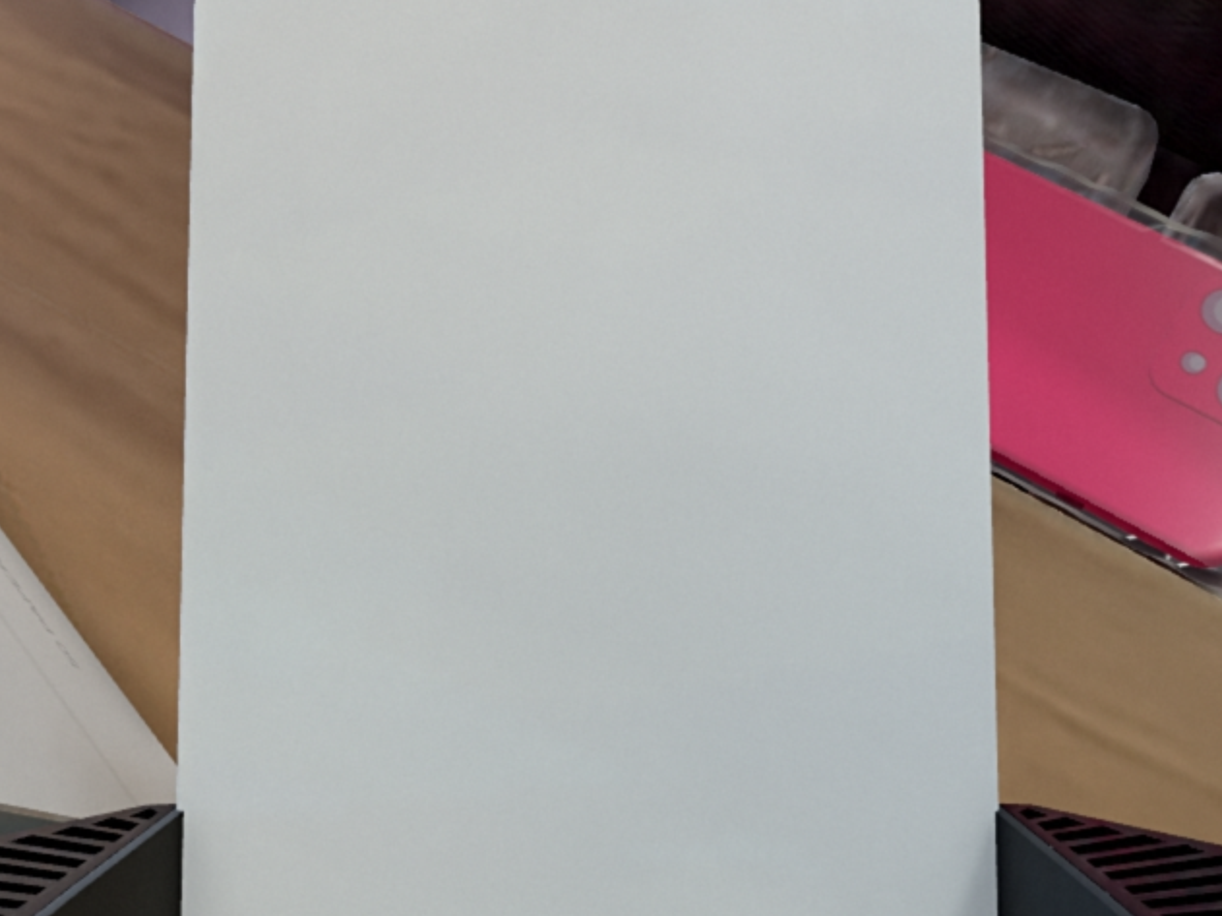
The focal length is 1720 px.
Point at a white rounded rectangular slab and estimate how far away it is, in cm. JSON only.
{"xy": [576, 727], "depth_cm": 17.0}
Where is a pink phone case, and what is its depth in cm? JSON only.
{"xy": [1157, 341], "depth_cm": 47.0}
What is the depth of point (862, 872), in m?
0.169
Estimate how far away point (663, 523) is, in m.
0.172
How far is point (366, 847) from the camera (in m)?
0.169
